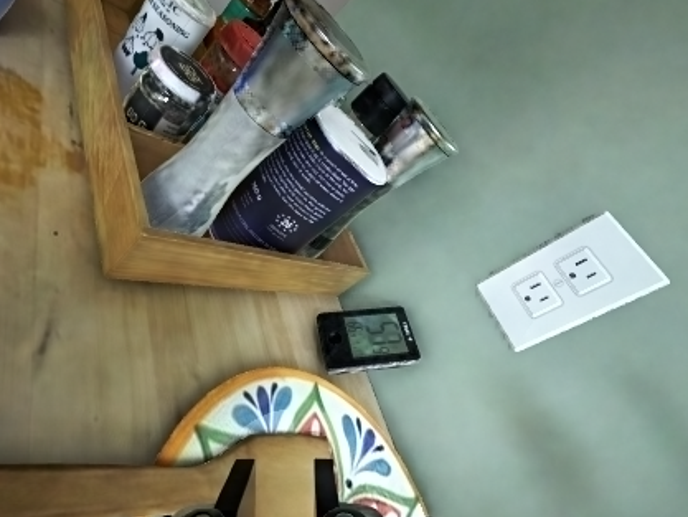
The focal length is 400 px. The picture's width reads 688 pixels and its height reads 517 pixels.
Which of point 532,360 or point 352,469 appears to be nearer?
point 352,469

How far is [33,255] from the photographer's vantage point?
0.225 meters

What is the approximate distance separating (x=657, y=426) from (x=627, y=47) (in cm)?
29.5

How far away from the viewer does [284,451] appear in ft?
0.892

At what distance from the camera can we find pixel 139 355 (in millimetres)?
244

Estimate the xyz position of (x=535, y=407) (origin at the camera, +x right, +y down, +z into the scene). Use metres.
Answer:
(0.151, 0.119, 0.344)

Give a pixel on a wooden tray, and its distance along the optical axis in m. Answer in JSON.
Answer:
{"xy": [152, 251], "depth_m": 0.249}

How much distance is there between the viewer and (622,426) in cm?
31.2

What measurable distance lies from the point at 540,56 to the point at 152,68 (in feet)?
1.130

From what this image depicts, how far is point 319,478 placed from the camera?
0.131 meters

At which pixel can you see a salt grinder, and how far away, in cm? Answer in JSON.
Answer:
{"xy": [182, 190], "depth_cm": 26.0}

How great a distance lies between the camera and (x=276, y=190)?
30.7 cm

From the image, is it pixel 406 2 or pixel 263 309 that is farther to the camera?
pixel 406 2

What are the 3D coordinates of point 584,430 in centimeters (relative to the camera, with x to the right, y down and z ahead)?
(17.7, 12.7, 32.3)

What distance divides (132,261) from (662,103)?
0.407m

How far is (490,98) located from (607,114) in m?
0.104

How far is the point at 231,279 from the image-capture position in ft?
1.071

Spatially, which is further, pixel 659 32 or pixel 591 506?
pixel 659 32

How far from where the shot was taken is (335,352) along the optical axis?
0.371 meters
